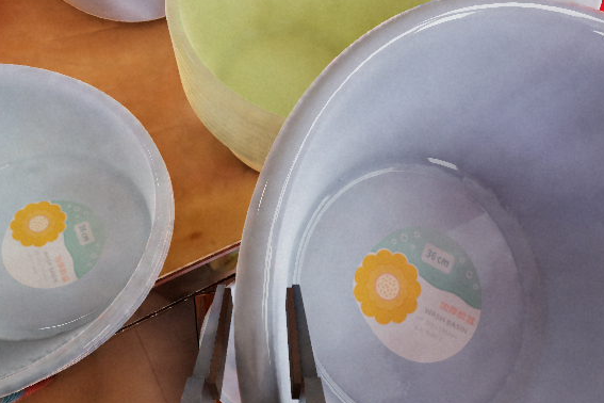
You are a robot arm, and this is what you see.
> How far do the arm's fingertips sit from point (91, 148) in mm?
402
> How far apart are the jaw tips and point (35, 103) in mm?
410
